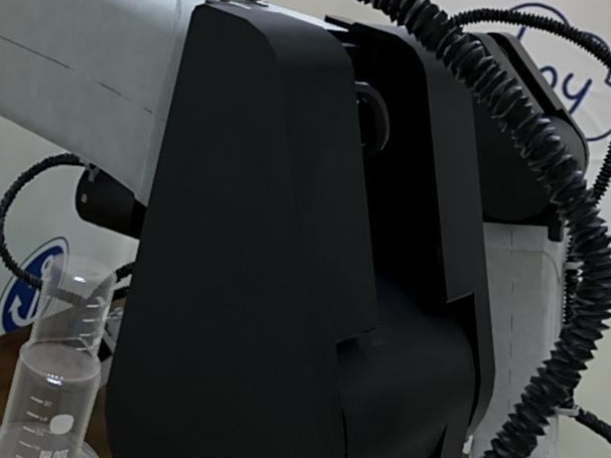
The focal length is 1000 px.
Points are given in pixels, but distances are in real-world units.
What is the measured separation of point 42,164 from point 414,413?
62.1 centimetres

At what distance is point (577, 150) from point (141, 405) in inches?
19.71

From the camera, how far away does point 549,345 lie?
67.1 cm

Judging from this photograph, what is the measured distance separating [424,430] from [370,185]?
2.88 inches

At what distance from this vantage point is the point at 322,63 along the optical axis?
215 mm

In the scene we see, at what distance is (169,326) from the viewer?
225 millimetres

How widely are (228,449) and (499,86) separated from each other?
4.09 inches

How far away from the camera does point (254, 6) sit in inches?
10.33

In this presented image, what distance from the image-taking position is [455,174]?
0.869ft

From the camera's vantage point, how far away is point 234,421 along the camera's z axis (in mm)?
218

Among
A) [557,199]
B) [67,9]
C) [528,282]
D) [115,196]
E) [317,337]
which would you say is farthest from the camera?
[115,196]

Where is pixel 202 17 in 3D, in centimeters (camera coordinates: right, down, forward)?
(-2.2, -4.5, 21.1)

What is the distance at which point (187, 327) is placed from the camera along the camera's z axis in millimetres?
222

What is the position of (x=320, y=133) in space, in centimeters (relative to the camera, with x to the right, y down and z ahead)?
(0.3, -2.0, 21.2)

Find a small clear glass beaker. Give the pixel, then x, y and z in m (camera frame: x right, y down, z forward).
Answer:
[61,350], at (-0.143, 0.072, 0.578)

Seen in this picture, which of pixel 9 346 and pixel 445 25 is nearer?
pixel 445 25

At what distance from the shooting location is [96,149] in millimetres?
262

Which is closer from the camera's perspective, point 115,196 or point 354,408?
point 354,408
